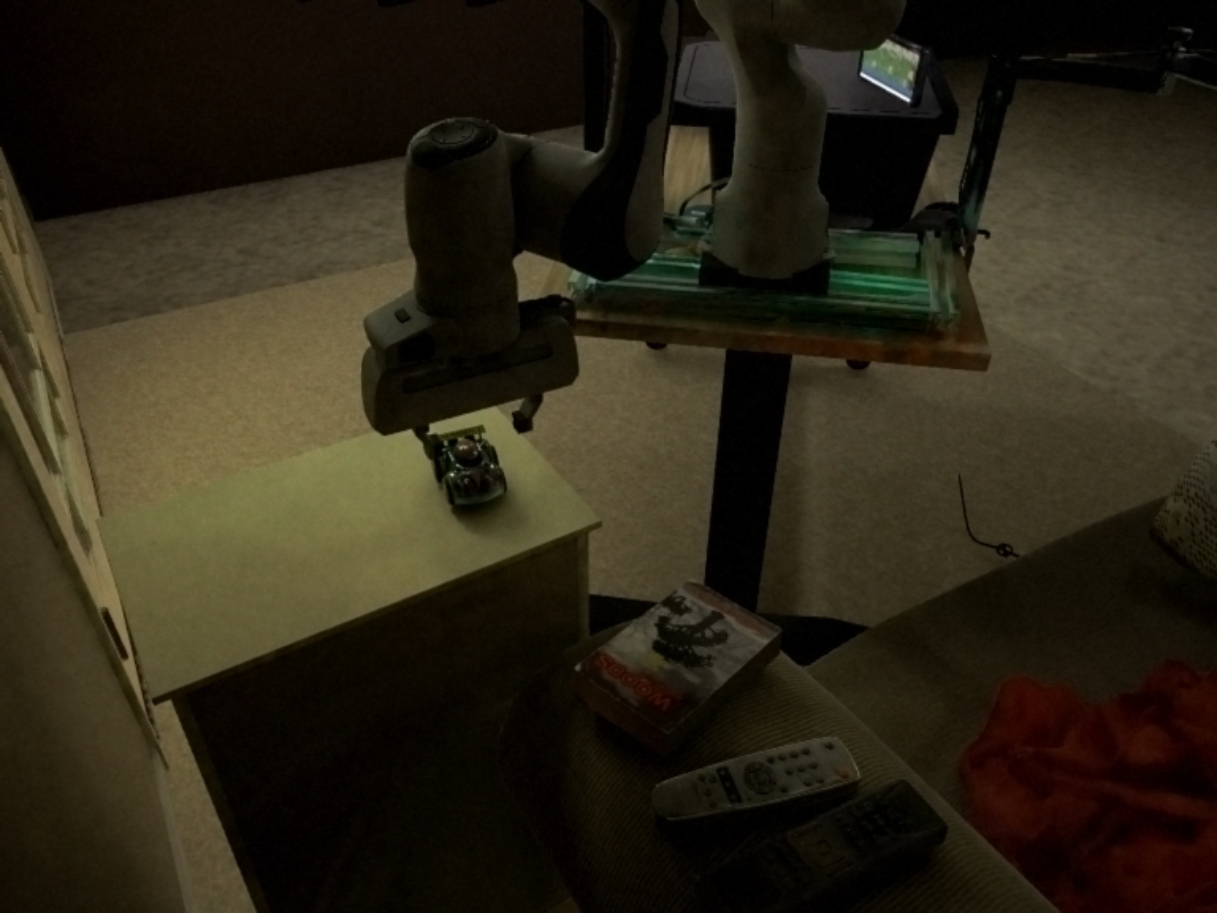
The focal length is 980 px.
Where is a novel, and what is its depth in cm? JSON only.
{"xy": [701, 630], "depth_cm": 90.3}
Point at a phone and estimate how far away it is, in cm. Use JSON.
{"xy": [907, 68], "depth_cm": 141.1}
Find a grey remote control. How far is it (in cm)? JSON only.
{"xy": [753, 779], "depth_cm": 77.1}
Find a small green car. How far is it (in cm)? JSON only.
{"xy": [458, 465], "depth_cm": 97.5}
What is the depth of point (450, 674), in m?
0.966
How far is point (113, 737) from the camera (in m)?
1.225
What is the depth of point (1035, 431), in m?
2.367
